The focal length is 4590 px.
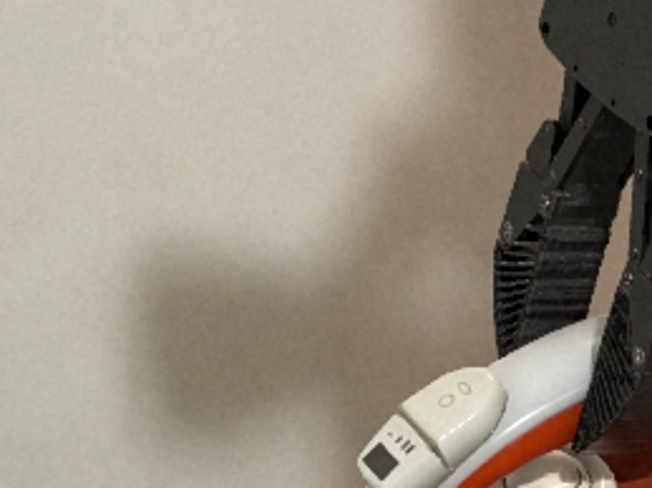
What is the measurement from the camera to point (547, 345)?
1.51 m

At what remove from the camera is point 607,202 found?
1.52 meters

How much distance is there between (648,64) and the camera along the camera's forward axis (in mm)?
1436

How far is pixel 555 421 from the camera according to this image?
1.50 m

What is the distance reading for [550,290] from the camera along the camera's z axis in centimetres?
152.5

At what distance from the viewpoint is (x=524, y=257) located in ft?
5.07

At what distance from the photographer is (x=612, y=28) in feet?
4.77

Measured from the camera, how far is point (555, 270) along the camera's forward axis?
152.2 cm

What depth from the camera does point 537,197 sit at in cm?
151.8
